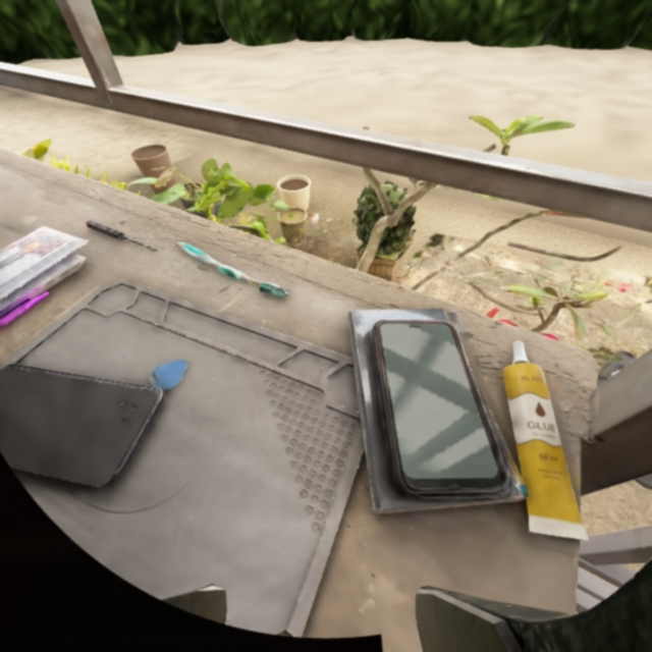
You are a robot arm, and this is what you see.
How should I move, left or right, to get my gripper in line with the yellow glue tube at [551, 487]? -> Right.
Operator question: how far should I jog the arm left/right and up/down to center on the black phone at [414, 383]? [inches] -> 2.9 inches to the right and 0.9 inches up.
Robot: what's my move to the flat rectangular box at [367, 391] in my own frame, on all axes? [inches] -> 1.5 inches to the right, 0.5 inches up and 6.3 inches forward.
Check the distance from my fingertips to the black rounded rectangular slab at [75, 448]. [inches] -> ~9.4 inches.
tool tip to point [103, 556], distance please
[inches] -> ~7.6 inches.
The black phone at [414, 383] — how far ahead of the fingertips along the approach axis? [inches] -> ~6.0 inches.
